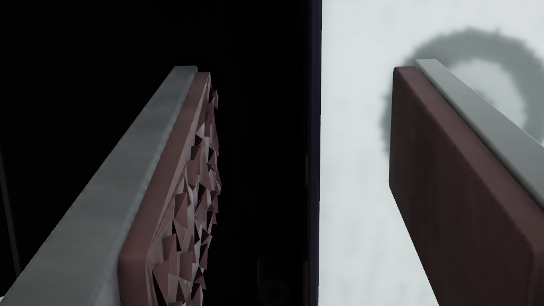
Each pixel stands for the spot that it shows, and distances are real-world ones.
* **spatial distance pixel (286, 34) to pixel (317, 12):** 0.026 m
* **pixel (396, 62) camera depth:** 0.113 m
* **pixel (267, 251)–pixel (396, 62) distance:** 0.042 m
